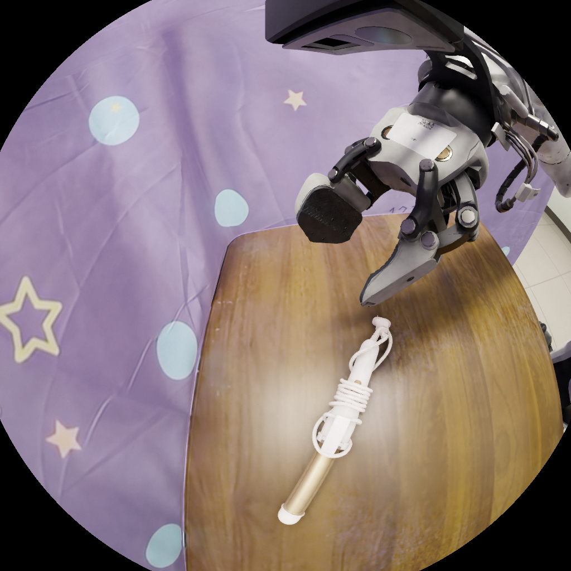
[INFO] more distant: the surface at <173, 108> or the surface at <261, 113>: surface at <261, 113>
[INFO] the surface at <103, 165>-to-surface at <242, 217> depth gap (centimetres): 28.6
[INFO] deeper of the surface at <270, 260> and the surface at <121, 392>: surface at <270, 260>
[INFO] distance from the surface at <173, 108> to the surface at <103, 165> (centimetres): 12.8
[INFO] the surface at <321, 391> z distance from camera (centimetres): 25.0
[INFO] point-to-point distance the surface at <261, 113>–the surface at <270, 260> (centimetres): 26.3
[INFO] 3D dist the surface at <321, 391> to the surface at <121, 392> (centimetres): 23.3
